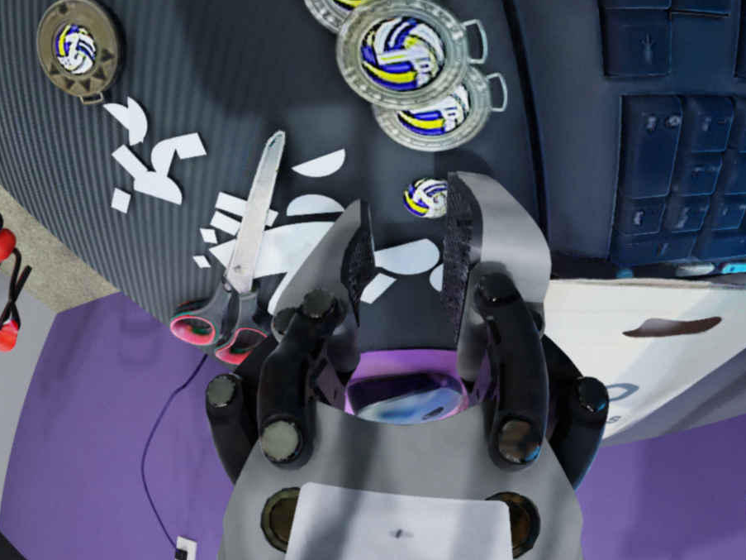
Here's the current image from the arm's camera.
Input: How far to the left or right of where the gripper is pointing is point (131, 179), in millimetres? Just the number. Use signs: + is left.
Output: +112
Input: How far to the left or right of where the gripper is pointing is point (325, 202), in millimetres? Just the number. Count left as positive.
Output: +30
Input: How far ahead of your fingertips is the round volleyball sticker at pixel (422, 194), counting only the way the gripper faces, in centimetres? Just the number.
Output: 0.6
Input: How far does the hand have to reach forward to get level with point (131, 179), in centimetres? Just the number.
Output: 0.9
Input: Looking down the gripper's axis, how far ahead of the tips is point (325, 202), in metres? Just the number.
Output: 0.006
